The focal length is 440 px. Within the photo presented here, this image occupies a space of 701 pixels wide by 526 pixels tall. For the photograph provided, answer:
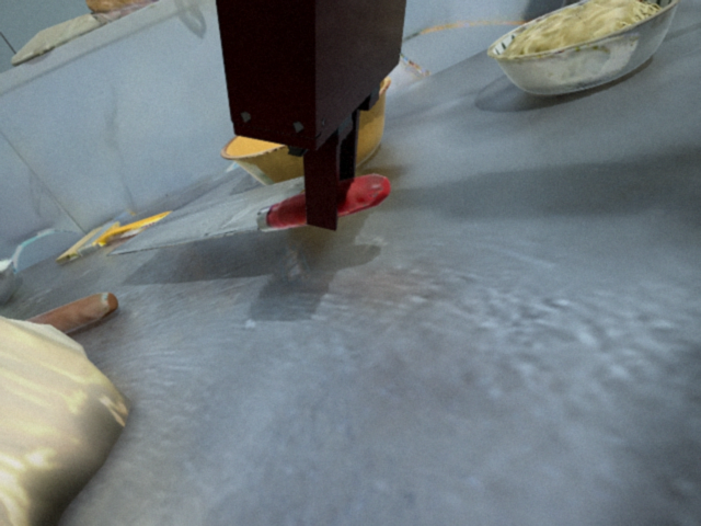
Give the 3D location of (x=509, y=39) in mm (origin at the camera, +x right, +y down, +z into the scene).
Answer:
(190, -266, 526)

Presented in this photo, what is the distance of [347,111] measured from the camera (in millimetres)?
235

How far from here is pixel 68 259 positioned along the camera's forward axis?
0.65 m

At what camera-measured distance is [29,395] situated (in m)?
0.25

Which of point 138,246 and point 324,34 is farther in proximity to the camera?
point 138,246

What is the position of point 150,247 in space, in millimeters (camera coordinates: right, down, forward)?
(-189, -15, 416)

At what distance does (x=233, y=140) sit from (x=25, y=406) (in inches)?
15.66

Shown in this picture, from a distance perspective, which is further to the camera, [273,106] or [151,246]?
[151,246]

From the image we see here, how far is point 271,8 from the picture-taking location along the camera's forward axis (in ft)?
0.57

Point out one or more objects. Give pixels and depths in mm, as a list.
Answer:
- wooden rolling pin (88, 311): 415 mm
- cleaver (276, 205): 334 mm
- yellow handled brush (101, 236): 649 mm
- flat pale slab (67, 33): 598 mm

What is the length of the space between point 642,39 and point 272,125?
1.254 ft

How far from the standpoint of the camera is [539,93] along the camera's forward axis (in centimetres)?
47.2

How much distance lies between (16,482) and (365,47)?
0.982ft

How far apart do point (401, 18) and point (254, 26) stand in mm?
154

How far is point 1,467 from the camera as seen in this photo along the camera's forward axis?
234 millimetres

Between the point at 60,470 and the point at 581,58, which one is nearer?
the point at 60,470

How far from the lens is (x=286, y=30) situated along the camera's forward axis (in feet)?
0.58

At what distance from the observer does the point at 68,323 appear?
1.373 ft
